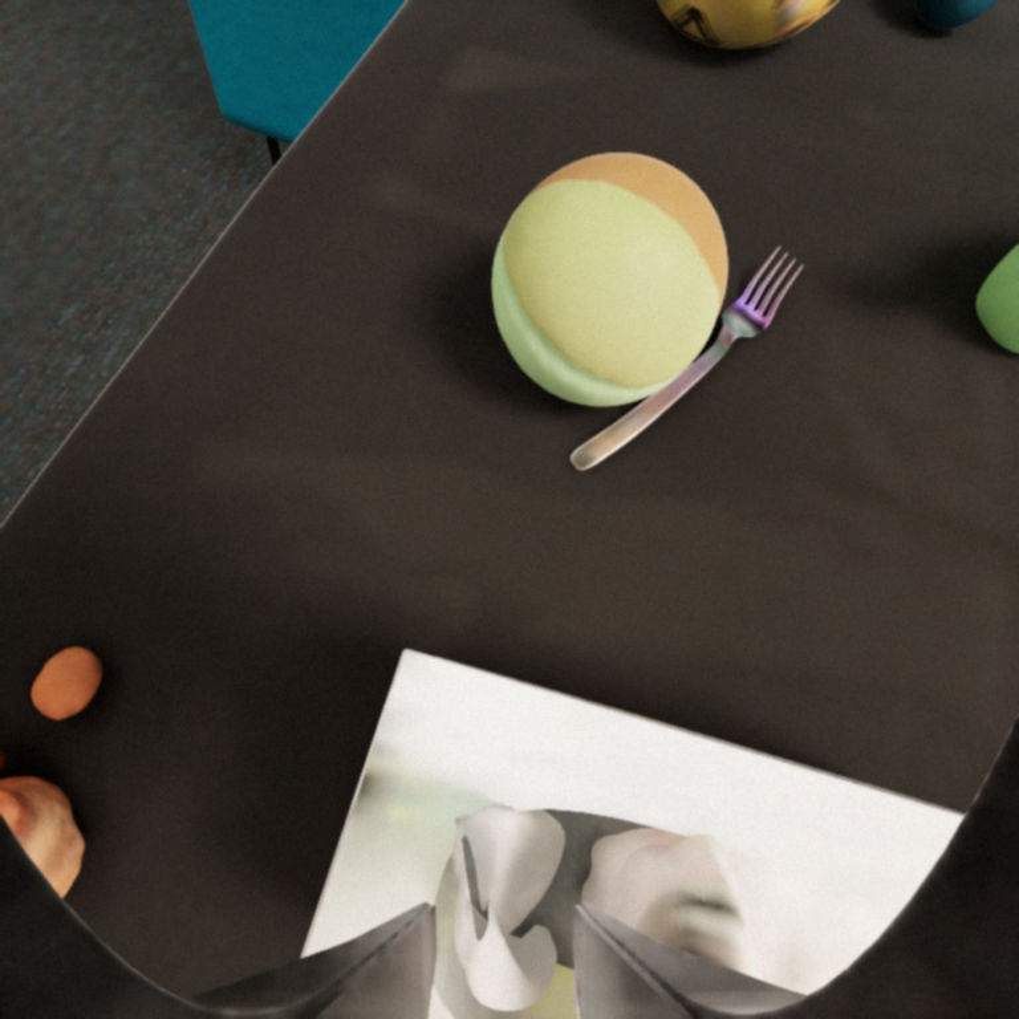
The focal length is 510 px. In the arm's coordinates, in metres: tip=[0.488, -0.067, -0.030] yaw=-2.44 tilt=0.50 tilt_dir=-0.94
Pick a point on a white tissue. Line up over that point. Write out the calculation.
White tissue: pixel (522, 871)
Spot straight below the gripper: (500, 864)
Gap right in the picture ≈ 0.006 m
Gap up in the picture ≈ -0.007 m
Picture right, in the arm's axes = (cos(yaw), sin(yaw)) = (cos(-2.44), sin(-2.44)) = (-0.764, -0.645)
Picture up, in the arm's axes = (-sin(yaw), cos(yaw)) = (0.645, -0.764)
Move = gap right × picture right + gap up × picture up = 0.006 × (-0.764, -0.645) + (-0.007) × (0.645, -0.764) = (-0.009, 0.001) m
Goal = tip + move = (0.488, -0.067) + (-0.009, 0.001) = (0.479, -0.066) m
Length of the move = √((-0.009)² + 0.001²) = 0.009 m
Lined up to begin with (within 0.02 m)? 0.009 < 0.02, so yes
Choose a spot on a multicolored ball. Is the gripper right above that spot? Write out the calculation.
Multicolored ball: pixel (646, 288)
Spot straight below the gripper: (500, 864)
Gap right in the picture ≈ 0.056 m
Gap up in the picture ≈ 0.188 m
Picture right, in the arm's axes = (cos(yaw), sin(yaw)) = (cos(-2.44), sin(-2.44)) = (-0.764, -0.645)
Picture up, in the arm's axes = (-sin(yaw), cos(yaw)) = (0.645, -0.764)
Move = gap right × picture right + gap up × picture up = 0.056 × (-0.764, -0.645) + 0.188 × (0.645, -0.764) = (0.078, -0.180) m
Goal = tip + move = (0.488, -0.067) + (0.078, -0.180) = (0.566, -0.247) m
Length of the move = √(0.078² + (-0.180)²) = 0.196 m
Lined up (within 0.02 m)? 0.196 ≥ 0.02, so no
